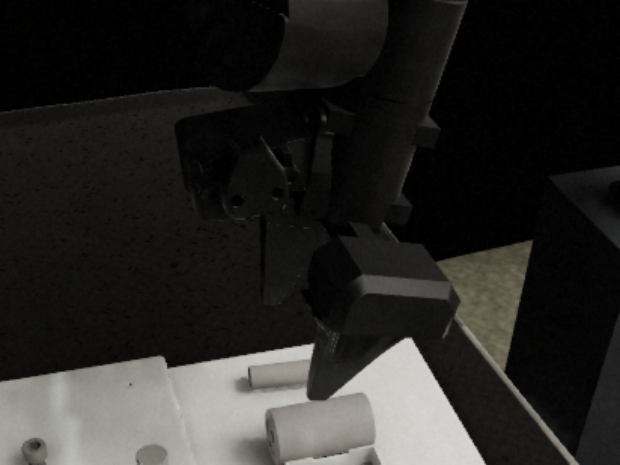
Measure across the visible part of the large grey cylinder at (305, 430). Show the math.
Actual span ~ 6.2 cm
Opposite edges: (268, 437), (374, 418)
Span in the image = sqrt((374 - 268)**2 + (437 - 418)**2) = 108 px
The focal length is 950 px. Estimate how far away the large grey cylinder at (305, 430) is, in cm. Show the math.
Depth = focal length * actual span / span in the image = 950 * 6.2 / 108 = 54.5 cm
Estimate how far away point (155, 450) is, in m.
0.49
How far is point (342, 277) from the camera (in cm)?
40.8
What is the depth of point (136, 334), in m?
0.65
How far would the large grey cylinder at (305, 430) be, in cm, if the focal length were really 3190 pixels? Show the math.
Depth = focal length * actual span / span in the image = 3190 * 6.2 / 108 = 183.1 cm
